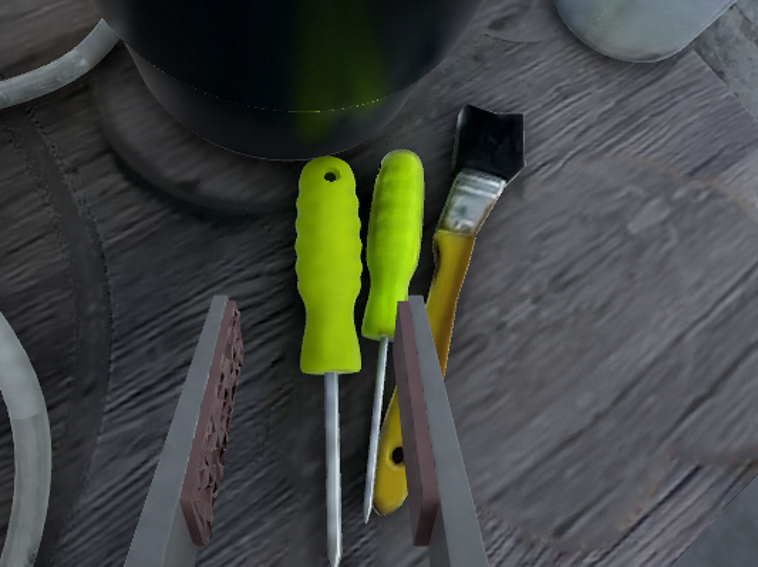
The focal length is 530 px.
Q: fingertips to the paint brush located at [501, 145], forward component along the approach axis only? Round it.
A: ~4 inches
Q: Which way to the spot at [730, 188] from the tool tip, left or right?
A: right
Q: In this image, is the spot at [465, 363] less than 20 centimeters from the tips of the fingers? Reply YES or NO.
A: YES
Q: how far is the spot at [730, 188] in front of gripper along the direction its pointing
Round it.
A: ~5 inches
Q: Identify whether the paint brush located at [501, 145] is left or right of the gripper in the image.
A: right
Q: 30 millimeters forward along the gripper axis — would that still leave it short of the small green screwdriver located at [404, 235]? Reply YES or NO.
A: YES
